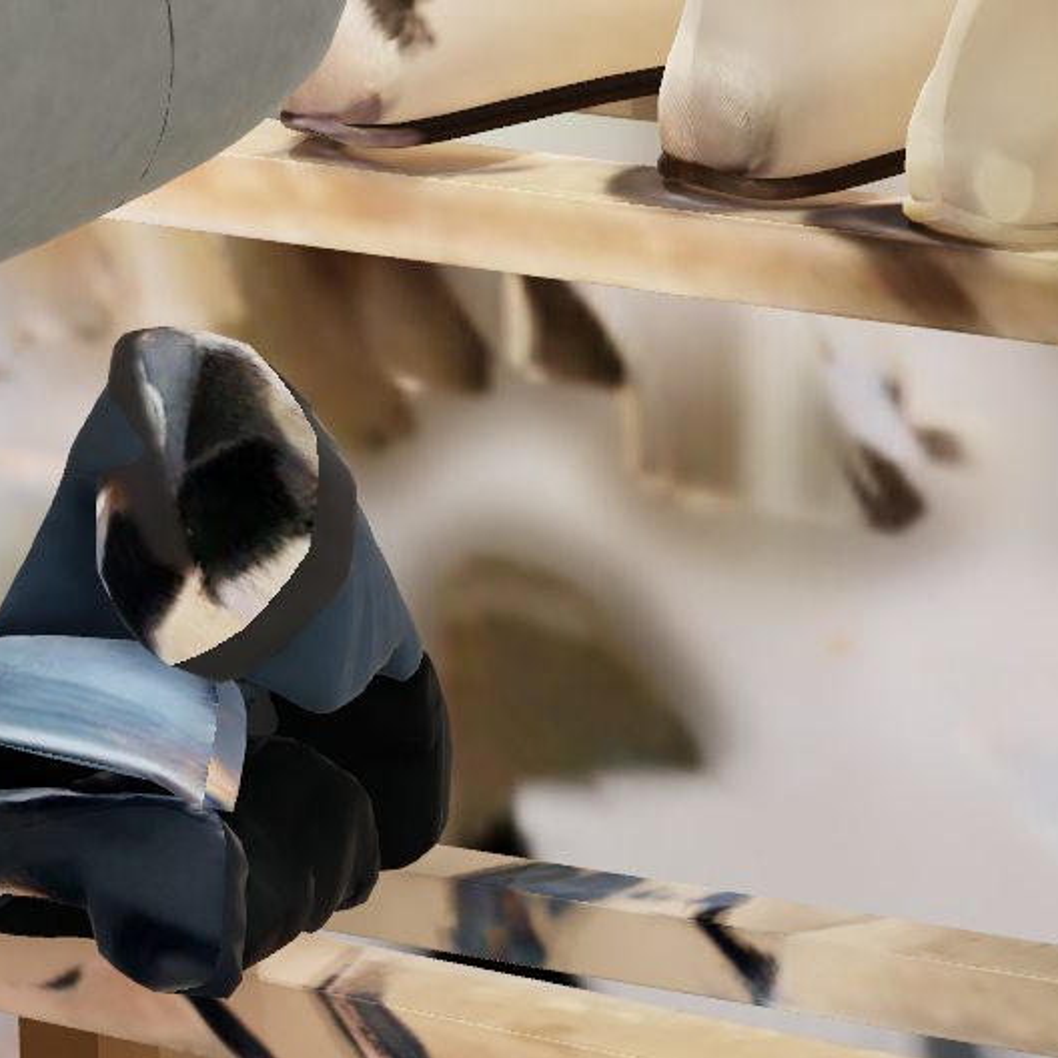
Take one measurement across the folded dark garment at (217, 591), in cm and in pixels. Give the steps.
Actual size ~ 11.7 cm
Edge pixels: (116, 772), (317, 415)
Size in pixels = sqrt((317 - 116)**2 + (772 - 415)**2) = 410 px
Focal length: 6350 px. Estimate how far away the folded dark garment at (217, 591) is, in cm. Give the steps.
Depth = focal length * actual size / size in pixels = 6350 * 11.7 / 410 = 181.2 cm
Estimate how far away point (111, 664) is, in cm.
182.7
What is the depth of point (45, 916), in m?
1.823
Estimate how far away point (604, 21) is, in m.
1.718
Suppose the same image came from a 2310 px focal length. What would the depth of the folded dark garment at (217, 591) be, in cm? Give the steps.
Depth = focal length * actual size / size in pixels = 2310 * 11.7 / 410 = 65.9 cm
